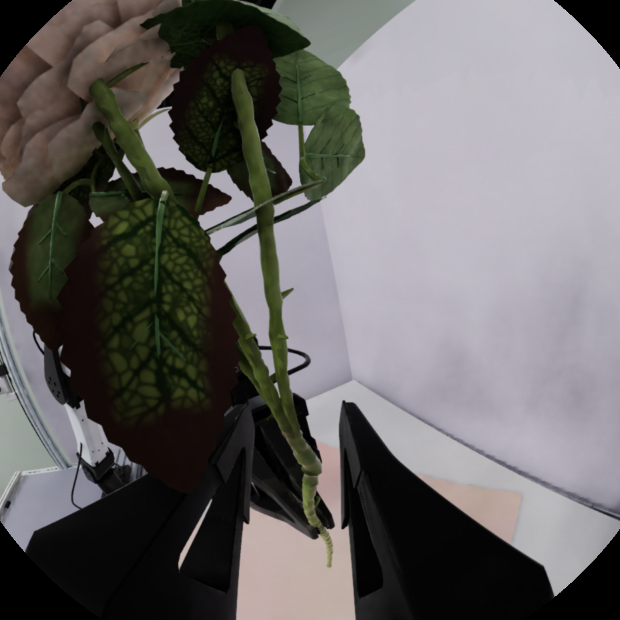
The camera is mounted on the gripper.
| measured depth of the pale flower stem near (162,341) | 3.1 cm |
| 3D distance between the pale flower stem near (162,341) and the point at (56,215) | 3.4 cm |
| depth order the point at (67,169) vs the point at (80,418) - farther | the point at (80,418) |
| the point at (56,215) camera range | 3.0 cm |
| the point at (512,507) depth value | 27.2 cm |
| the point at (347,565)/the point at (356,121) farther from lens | the point at (347,565) |
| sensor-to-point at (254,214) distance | 7.1 cm |
